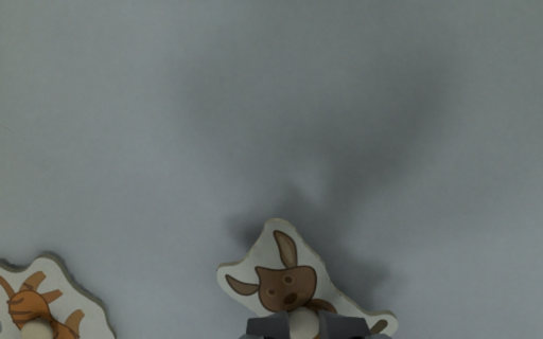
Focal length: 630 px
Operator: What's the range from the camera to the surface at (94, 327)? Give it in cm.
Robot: 26.6 centimeters
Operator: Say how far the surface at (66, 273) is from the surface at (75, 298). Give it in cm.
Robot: 1.1 centimeters
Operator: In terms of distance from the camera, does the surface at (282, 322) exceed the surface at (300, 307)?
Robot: nope
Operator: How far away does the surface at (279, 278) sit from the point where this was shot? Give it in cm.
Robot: 22.6 centimeters
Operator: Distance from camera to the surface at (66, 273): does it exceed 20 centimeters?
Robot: yep
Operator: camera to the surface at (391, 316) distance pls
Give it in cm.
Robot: 23.2 centimeters
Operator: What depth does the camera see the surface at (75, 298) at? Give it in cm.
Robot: 26.0 centimeters
